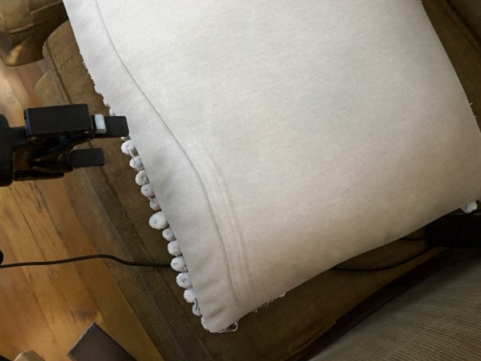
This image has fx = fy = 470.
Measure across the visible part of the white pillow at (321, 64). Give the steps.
Actual size ≈ 38.7 cm
Endpoints: (128, 155), (427, 15)
Size in the image = sqrt((427 - 128)^2 + (155 - 15)^2) = 330 px
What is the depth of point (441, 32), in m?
0.730
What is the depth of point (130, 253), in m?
0.589
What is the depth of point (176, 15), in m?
0.523
